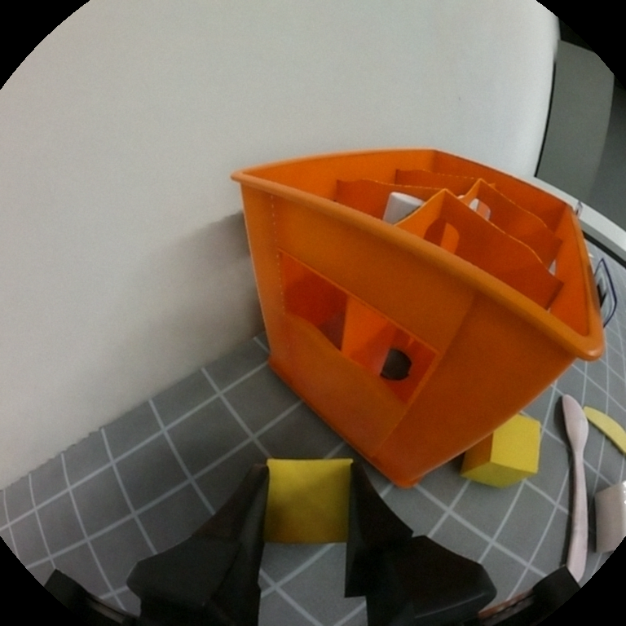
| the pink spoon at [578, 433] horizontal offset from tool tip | Right: 203 millimeters. |
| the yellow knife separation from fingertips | 245 millimeters. |
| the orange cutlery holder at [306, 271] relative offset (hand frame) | Left: 3 millimeters, up: 83 millimeters and forward: 82 millimeters. |
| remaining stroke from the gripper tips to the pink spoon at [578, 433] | 14 millimeters. |
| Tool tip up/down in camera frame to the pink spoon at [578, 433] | Down. |
